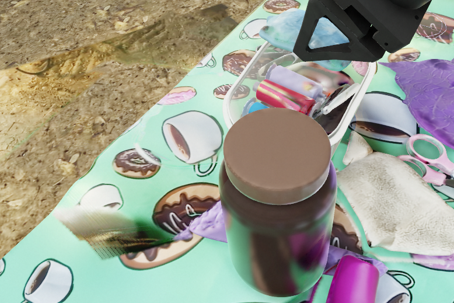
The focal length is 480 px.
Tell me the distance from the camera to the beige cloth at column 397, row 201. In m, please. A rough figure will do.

About 0.41 meters

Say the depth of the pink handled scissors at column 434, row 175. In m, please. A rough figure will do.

About 0.41 meters

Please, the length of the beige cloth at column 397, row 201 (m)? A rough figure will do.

About 0.10 meters

